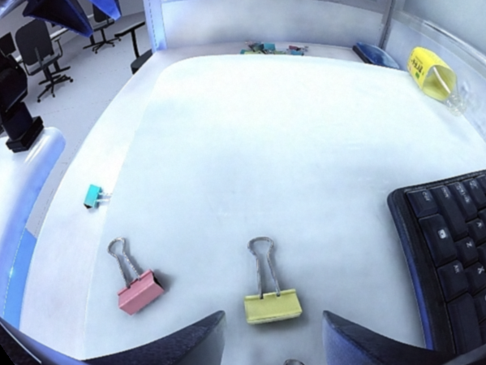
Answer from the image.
The lateral correction needed for the clear bottle is to the right.
Relative to the end effector, the turquoise clip @ [90, 195] falls on the left.
With respect to the fingers, the pink clip @ [144, 287] is located on the left.
In the gripper's forward direction, the gap from the tips to the pink clip @ [144, 287] measures 14 mm.
Measured left/right from the fingertips, the spot at pixel [264, 75] sits 8 mm to the left.
The yellow clip @ [262, 310] is located 17 mm from the end effector's fingertips.
